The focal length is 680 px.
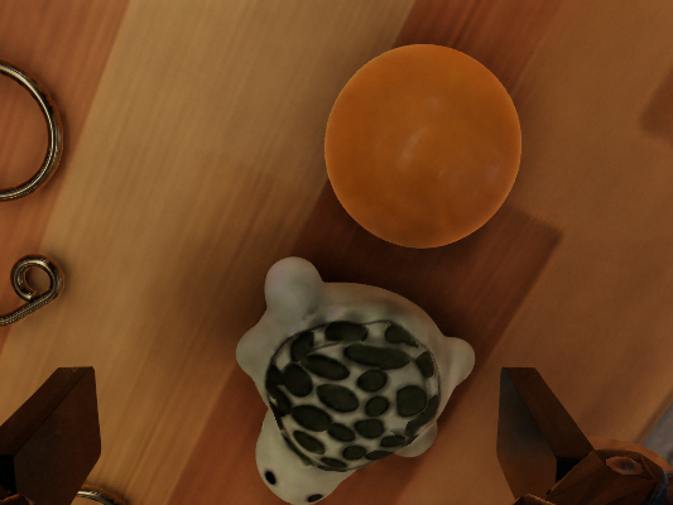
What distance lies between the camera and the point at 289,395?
160mm

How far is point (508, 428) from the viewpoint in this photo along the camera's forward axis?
0.454ft

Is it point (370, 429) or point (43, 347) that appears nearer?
point (370, 429)

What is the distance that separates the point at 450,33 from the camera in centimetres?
16.0

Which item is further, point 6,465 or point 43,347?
point 43,347

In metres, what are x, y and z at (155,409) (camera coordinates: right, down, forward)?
(-0.051, 0.045, 0.193)

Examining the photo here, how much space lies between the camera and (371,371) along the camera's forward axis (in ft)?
0.52

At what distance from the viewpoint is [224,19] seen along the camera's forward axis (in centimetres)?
16.0

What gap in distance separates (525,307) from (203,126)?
0.313 feet

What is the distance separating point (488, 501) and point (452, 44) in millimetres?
129

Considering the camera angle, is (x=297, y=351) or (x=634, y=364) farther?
(x=634, y=364)

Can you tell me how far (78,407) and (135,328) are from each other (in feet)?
0.17

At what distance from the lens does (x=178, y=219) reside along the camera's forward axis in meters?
0.18

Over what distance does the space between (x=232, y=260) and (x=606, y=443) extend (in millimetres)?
100

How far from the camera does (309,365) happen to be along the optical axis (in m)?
0.15

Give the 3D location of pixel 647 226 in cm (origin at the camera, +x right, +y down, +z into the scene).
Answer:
(7.9, -0.7, 17.3)

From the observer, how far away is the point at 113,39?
0.16m

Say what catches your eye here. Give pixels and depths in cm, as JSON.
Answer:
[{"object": "orange", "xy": [395, 166], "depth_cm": 12.9}, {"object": "white turtle", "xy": [321, 350], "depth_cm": 15.5}]
